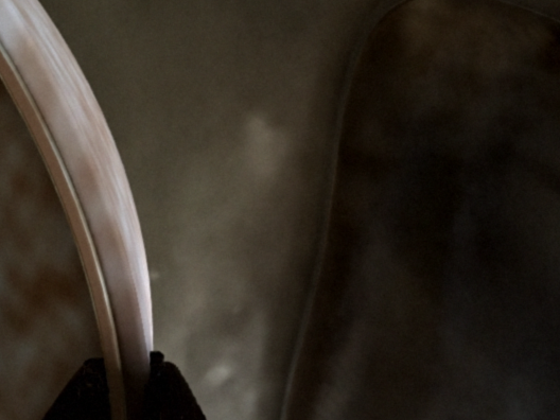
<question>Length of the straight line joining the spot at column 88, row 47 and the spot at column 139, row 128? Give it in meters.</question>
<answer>0.024 m.</answer>
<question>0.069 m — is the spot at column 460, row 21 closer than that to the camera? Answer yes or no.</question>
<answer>No.</answer>
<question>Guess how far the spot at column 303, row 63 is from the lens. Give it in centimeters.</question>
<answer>16.0 cm.</answer>
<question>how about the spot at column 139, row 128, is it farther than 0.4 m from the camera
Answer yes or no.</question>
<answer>No.</answer>
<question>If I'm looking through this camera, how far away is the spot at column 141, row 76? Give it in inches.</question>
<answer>6.1 in.</answer>
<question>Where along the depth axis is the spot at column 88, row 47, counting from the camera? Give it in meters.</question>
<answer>0.152 m.</answer>
